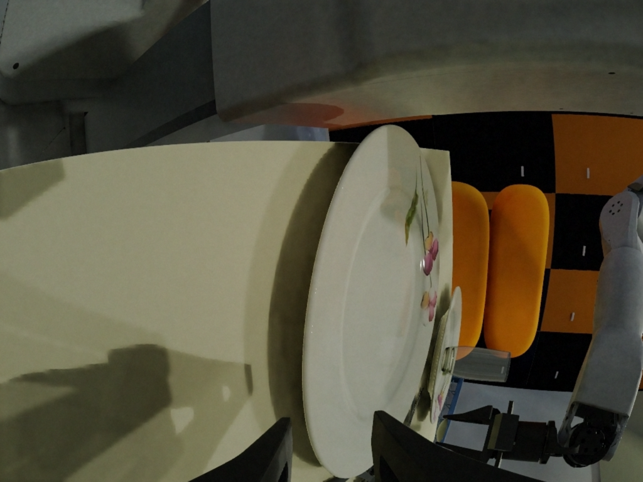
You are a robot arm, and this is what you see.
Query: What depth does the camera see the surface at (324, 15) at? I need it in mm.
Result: 140
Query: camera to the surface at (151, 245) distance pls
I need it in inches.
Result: 3.3
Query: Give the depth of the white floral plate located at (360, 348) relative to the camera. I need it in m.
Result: 0.192
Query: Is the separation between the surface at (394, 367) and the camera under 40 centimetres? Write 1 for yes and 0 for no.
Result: 1
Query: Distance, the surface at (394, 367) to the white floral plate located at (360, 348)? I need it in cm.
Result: 9.7
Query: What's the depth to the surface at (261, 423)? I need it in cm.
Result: 12.6
